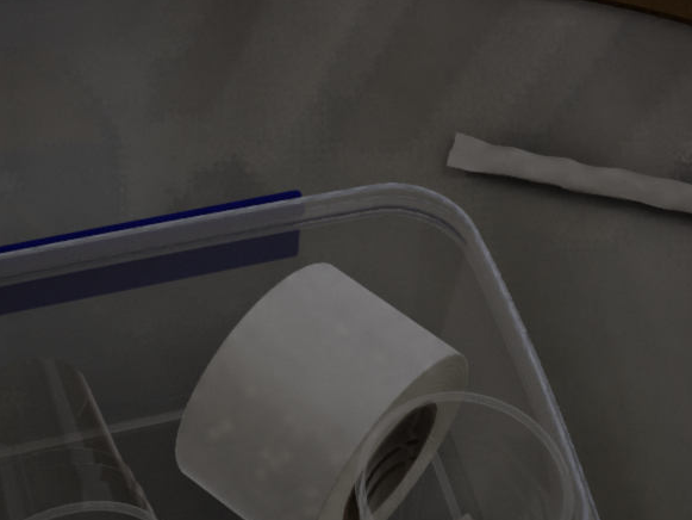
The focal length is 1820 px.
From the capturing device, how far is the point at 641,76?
573 mm

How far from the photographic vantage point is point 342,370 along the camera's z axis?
1.386ft

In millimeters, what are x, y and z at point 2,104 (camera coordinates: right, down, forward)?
(-104, -47, 552)

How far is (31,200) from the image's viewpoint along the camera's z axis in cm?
53.0

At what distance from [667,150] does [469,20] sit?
0.256 ft

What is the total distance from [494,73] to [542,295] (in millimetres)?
85

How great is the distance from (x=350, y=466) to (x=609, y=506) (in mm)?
94

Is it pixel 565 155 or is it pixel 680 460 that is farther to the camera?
pixel 565 155

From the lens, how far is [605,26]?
585 mm

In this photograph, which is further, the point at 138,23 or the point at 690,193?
the point at 138,23

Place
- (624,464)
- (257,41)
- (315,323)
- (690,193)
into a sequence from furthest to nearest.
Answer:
(257,41) → (690,193) → (624,464) → (315,323)

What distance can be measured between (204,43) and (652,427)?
0.187m

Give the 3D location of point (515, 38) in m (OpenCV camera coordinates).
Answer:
(0.054, -0.070, 0.580)

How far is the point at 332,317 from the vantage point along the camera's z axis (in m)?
0.432

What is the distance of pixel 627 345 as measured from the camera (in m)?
0.512

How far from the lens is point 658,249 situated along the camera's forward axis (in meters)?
0.533

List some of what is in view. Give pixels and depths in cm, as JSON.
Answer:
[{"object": "white wrapped straw", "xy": [463, 146], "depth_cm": 54.7}]

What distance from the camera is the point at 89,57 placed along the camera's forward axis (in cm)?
56.5
